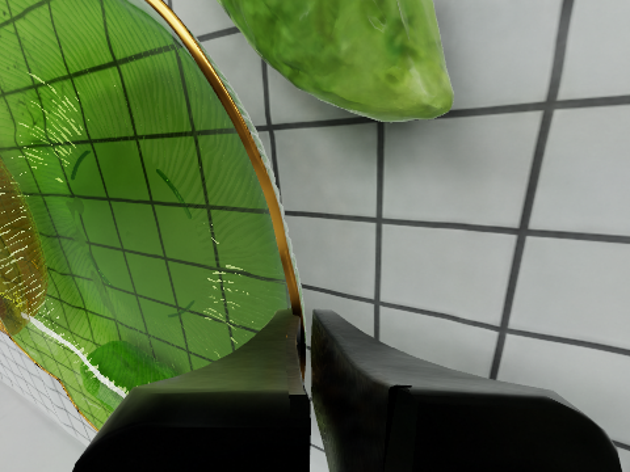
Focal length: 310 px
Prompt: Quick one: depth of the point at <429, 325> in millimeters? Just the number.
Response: 140

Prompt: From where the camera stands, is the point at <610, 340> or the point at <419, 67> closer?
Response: point at <419, 67>

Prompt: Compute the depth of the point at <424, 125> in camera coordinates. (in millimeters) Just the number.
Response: 111

